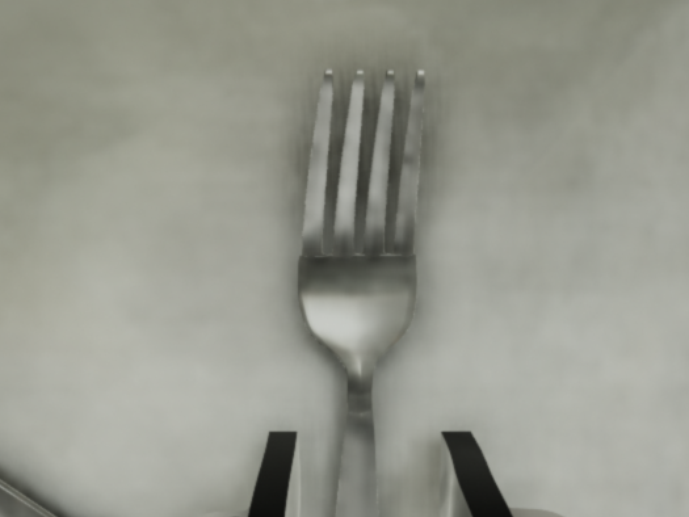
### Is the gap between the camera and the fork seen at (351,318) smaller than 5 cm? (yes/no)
no

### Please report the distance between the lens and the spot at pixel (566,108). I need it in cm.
13.1 cm

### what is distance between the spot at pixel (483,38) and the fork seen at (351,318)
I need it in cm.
7.1 cm

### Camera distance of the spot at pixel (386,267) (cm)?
13.4 cm

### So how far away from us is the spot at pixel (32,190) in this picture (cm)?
12.6 cm

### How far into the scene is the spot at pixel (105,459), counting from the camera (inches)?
5.6 in

